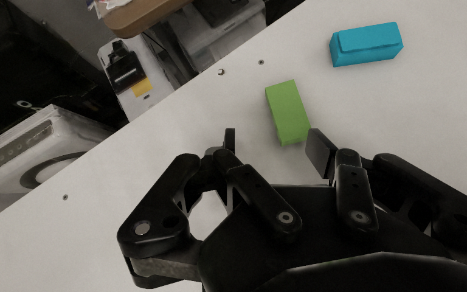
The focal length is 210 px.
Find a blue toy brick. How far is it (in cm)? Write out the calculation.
Location: (373, 39)
Edge pixels: (363, 26), (369, 62)
Size in the image = sqrt((369 - 363)^2 + (62 - 26)^2) = 36 px
Physical size ≈ 3.8 cm
Distance = focal length * physical size / size in the image = 210 * 3.8 / 36 = 22.2 cm
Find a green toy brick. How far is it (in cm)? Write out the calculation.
Location: (287, 128)
Edge pixels: (279, 83), (297, 142)
Size in the image = sqrt((297 - 279)^2 + (142 - 83)^2) = 62 px
Physical size ≈ 6.6 cm
Distance = focal length * physical size / size in the image = 210 * 6.6 / 62 = 22.4 cm
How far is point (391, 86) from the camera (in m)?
0.227
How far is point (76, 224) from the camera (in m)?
0.250
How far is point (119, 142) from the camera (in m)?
0.269
